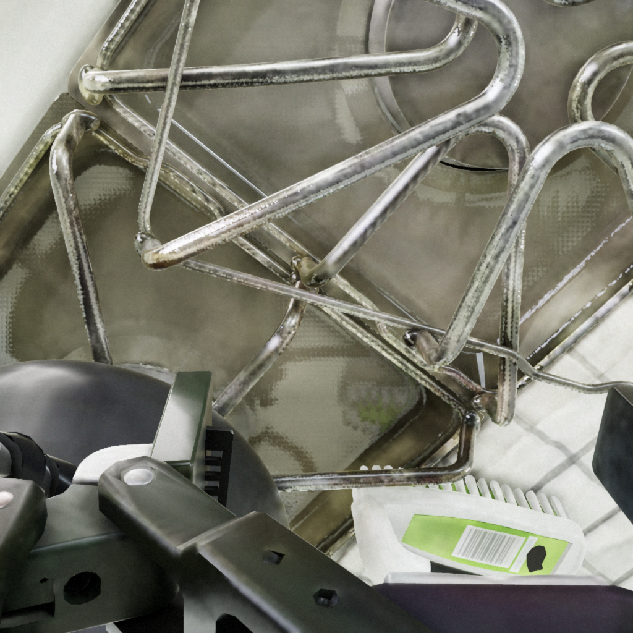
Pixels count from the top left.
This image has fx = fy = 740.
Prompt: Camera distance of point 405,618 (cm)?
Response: Approximately 7.9 centimeters.

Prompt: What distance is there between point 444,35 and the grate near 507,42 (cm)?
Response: Roughly 6.1 centimeters.

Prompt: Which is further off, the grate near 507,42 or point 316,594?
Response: Looks like the grate near 507,42.

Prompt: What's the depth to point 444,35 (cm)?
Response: Estimated at 24.7 centimeters.

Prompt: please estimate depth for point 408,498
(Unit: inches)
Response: Maybe 12.4 inches.

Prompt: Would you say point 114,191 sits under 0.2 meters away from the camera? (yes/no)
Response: No

